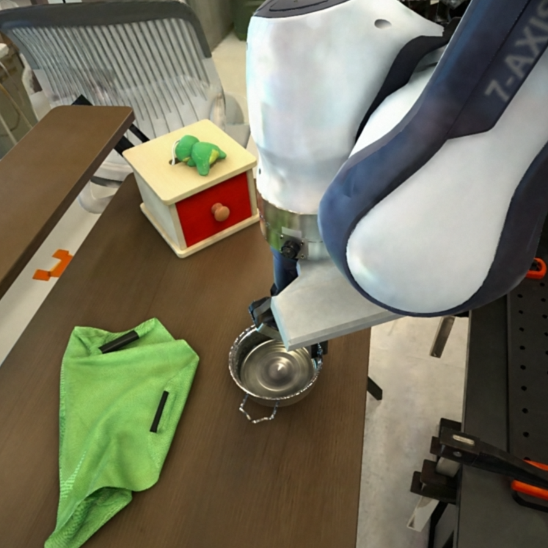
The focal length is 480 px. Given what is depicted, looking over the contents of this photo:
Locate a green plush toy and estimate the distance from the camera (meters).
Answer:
(189, 143), 0.652 meters

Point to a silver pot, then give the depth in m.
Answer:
[271, 387], 0.515 m

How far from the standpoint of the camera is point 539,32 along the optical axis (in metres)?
0.151

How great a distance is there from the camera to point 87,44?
959mm

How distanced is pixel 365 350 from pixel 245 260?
0.220 metres

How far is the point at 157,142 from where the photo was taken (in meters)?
0.718

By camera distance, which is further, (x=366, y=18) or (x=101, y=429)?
(x=101, y=429)

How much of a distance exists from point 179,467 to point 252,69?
392mm

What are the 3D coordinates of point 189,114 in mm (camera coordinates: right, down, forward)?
(-204, -386, 1150)

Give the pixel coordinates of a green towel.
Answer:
[151, 383]

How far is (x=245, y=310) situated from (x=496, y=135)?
0.478m

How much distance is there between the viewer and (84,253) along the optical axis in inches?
28.46

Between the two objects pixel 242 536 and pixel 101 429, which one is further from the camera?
pixel 101 429

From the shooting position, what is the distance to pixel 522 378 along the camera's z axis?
497mm

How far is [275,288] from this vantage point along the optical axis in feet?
1.446

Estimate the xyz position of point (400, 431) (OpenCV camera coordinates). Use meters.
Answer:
(0.324, 0.402, 1.235)

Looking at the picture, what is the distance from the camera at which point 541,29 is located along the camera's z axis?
0.492 feet

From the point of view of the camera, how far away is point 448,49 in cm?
17.2

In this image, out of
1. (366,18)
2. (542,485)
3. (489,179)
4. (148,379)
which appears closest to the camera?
(489,179)

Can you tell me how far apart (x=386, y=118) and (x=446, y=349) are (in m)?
1.270
